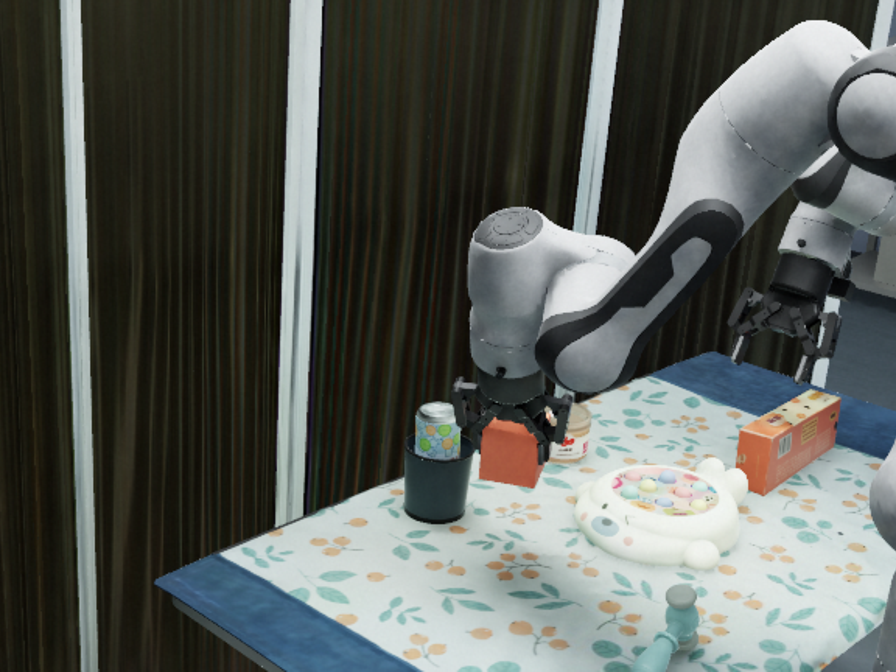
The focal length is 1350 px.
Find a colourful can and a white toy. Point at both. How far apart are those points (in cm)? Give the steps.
Colourful can: at (444, 436), depth ≈ 169.0 cm
White toy: at (674, 509), depth ≈ 170.8 cm
Gap across the image ≈ 30.5 cm
Depth gap = 170.8 − 169.0 = 1.8 cm
Distance = √(gap across the image² + depth gap²) = √(30.5² + 1.8²) = 30.6 cm
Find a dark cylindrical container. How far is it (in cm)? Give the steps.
Position in the image: (441, 498)
Opposite edges: (404, 477), (469, 479)
Apparent size = √((469 − 404)² + (479 − 477)²) = 65 px
True size ≈ 8.3 cm
Depth = focal length × true size / apparent size = 1350 × 8.3 / 65 = 172.4 cm
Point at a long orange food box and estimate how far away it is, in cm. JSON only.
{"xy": [761, 461], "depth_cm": 185.9}
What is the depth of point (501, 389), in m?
1.477
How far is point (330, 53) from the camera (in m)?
2.130
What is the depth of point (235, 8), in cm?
192.8
